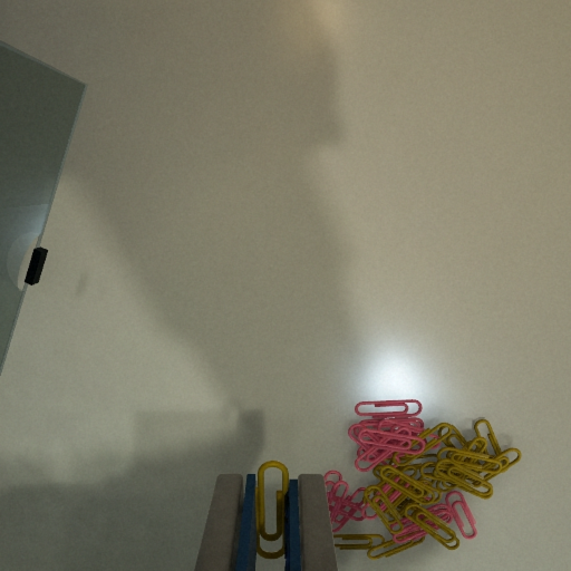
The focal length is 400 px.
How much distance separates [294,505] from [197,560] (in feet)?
0.072

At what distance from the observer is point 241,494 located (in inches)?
3.53

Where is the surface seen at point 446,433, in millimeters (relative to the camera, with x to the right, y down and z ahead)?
(69, 63, 171)

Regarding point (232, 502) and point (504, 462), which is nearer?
point (232, 502)

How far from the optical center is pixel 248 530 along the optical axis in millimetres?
79

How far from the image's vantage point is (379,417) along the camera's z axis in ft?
0.574

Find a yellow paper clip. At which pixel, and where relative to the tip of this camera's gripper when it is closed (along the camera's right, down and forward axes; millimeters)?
(284, 478), offset (3, -9, -6)

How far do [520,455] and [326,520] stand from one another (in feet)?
0.443

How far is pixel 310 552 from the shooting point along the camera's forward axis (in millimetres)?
75

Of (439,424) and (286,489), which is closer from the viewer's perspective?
(286,489)

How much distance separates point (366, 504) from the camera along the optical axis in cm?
18.0

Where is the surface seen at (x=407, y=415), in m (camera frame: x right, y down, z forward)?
(0.053, 0.057, 0.175)

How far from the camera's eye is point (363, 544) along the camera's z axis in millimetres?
193

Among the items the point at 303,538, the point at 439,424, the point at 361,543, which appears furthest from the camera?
the point at 361,543

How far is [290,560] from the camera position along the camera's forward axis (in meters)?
0.074

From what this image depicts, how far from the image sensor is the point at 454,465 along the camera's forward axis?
0.171 metres

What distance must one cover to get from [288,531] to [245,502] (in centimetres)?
1.1

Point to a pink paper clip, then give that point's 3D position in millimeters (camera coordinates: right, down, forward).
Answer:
(364, 441), at (33, 66, 169)

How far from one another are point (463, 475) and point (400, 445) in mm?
33
